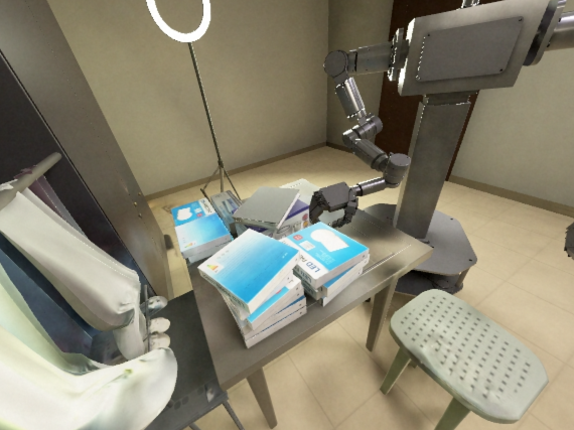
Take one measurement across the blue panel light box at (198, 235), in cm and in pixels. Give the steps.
True span ≈ 17.5 cm
Edge pixels: (178, 243), (225, 226)
Span in the image = √((225 - 178)² + (243 - 226)²) = 50 px
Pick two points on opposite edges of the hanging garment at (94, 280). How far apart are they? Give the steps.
True span ≈ 47.9 cm
Edge pixels: (13, 199), (145, 332)
Span in the image = √((145 - 13)² + (332 - 199)²) = 187 px
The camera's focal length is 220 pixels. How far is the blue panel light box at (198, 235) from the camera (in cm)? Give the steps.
Depth = focal length · true span / span in the image = 220 · 17.5 / 50 = 77.0 cm
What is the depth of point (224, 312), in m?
0.601
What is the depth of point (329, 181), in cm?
269.9
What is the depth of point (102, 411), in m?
0.409
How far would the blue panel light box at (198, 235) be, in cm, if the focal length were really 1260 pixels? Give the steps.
Depth = focal length · true span / span in the image = 1260 · 17.5 / 50 = 441.0 cm
